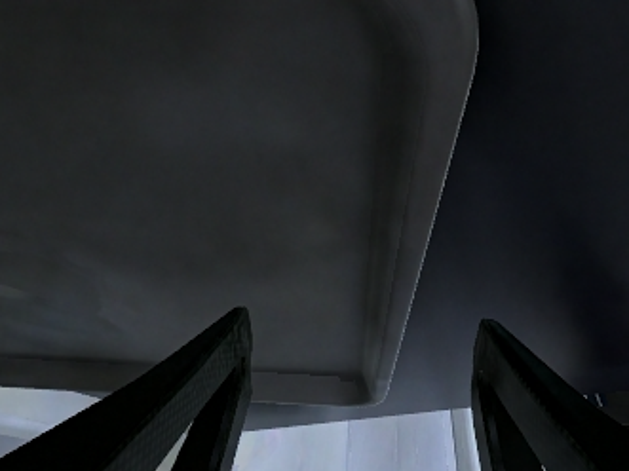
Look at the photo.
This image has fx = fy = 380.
Please report the distance between the lens and the surface at 198,105. -> 10.3 cm
Based on this photo, what's the distance between the surface at 424,445 and the surface at 217,40? -> 137.1 cm
Verify: the surface at 225,139 has smaller depth from the camera than the surface at 504,340. Write 1 for yes and 0 for no. -> 0
Depth of the surface at 424,445 minus depth of the surface at 481,354? -> 112.4 cm
I need to know if the surface at 99,359 is closer than 60 cm to the camera. Write 1 for yes and 0 for no. -> 1
Is the surface at 217,40 in excess of 20 cm from the lens? Write 1 for yes and 0 for no. -> 0
